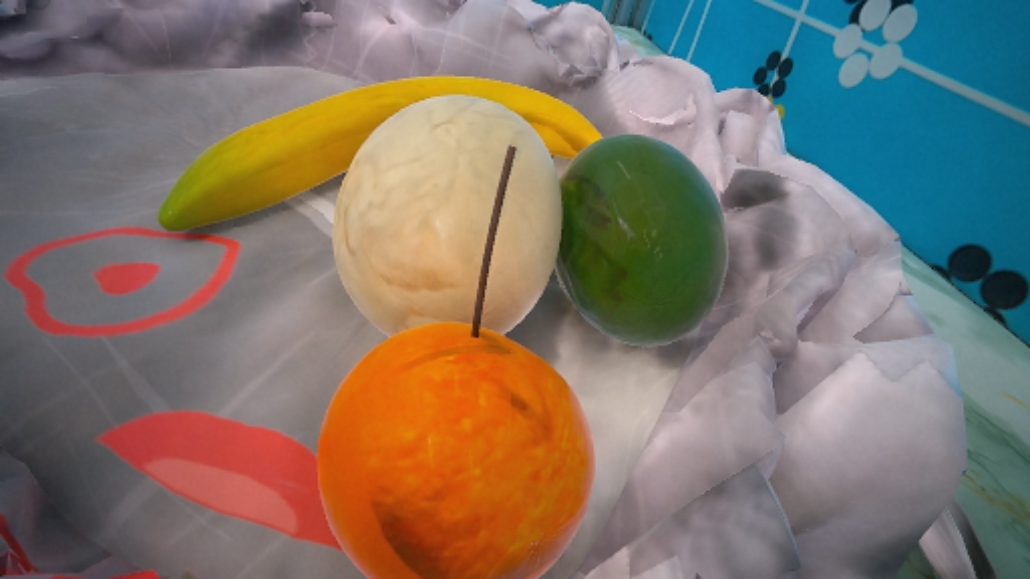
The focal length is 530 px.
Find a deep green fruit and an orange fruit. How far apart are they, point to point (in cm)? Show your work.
Deep green fruit: at (626, 232), depth ≈ 13.7 cm
Orange fruit: at (415, 425), depth ≈ 8.3 cm
Difference across the image ≈ 5.7 cm
Depth difference = 13.7 − 8.3 = 5.4 cm
Total distance = √(difference across the image² + depth difference²) = √(5.7² + 5.4²) = 7.9 cm
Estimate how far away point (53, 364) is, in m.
0.127
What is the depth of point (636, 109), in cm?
26.5
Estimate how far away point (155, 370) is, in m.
0.131
